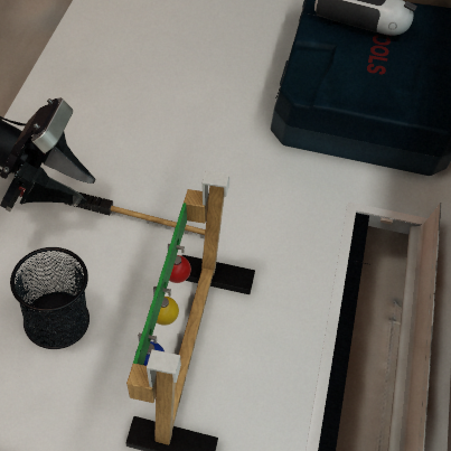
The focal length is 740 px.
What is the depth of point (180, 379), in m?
0.870
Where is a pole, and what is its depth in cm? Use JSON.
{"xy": [105, 205], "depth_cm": 104.7}
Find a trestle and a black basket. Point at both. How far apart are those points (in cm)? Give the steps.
Trestle: pixel (167, 434), depth ≈ 81.3 cm
Black basket: pixel (55, 336), depth ≈ 90.1 cm
Offset in the image plane ≈ 16.3 cm
Depth offset = 90.1 - 81.3 = 8.8 cm
Total distance = sqrt(offset in the image plane^2 + depth offset^2) = sqrt(16.3^2 + 8.8^2) = 18.5 cm
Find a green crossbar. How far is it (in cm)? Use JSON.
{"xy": [193, 199], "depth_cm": 87.1}
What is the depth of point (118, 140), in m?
1.149
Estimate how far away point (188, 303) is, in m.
0.964
